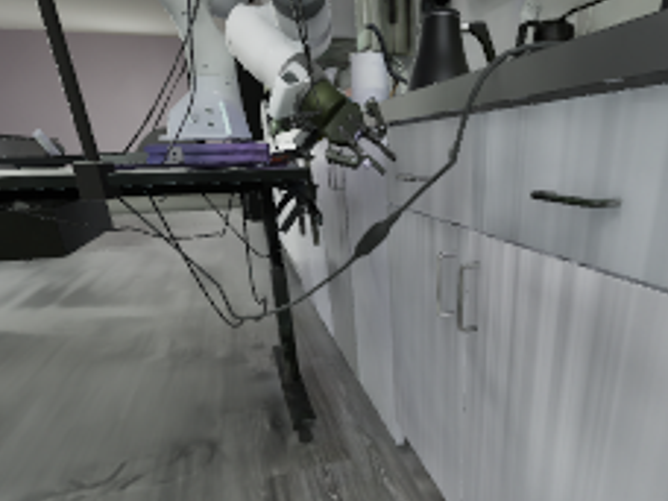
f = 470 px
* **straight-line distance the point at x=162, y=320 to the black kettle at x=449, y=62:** 7 ft
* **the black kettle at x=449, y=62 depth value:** 3 ft
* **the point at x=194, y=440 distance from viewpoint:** 5 ft
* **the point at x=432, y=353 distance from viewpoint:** 3 ft
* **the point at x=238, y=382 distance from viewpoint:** 6 ft
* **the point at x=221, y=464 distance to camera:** 4 ft
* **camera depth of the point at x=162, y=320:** 8 ft
